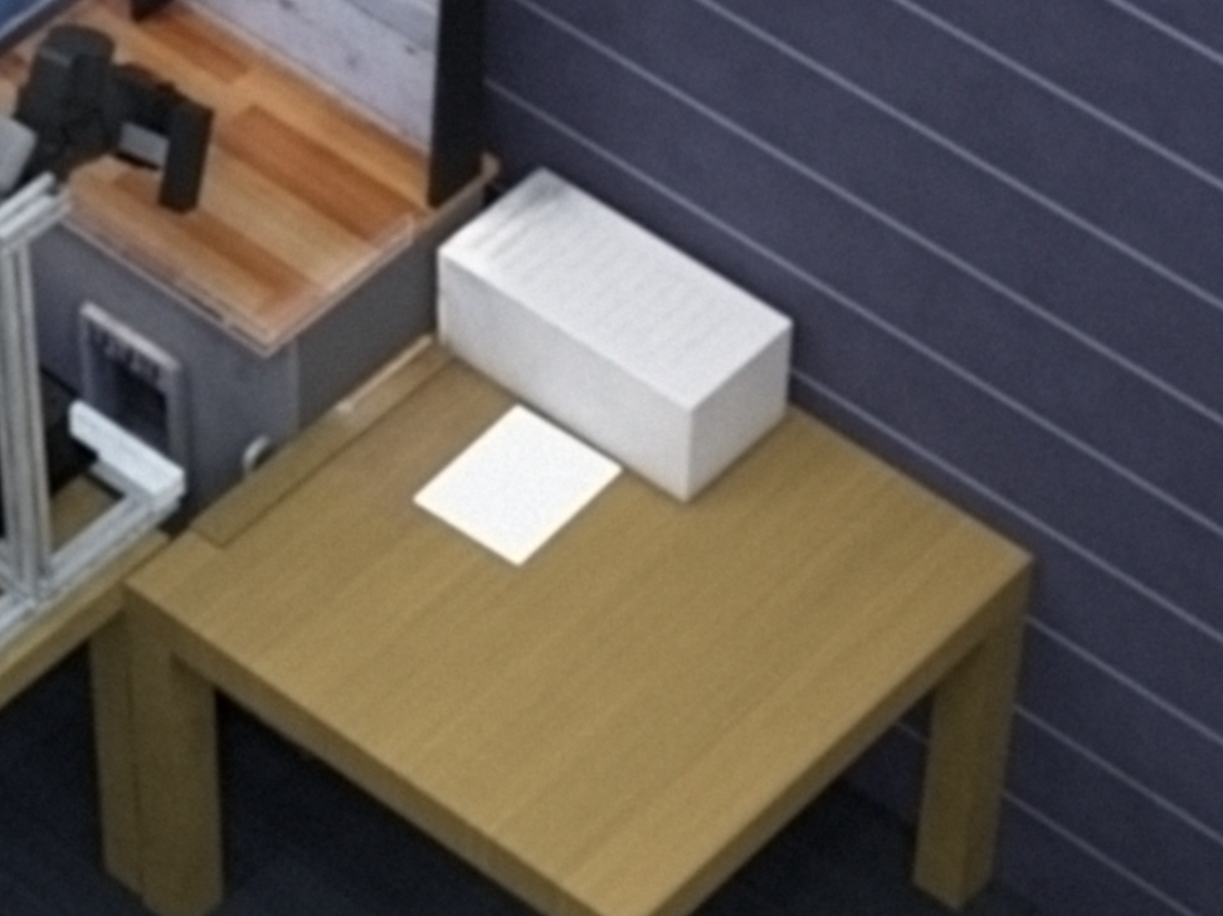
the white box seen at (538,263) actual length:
0.32 m.
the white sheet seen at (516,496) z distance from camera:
4.35 m.
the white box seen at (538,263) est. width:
0.18 m.
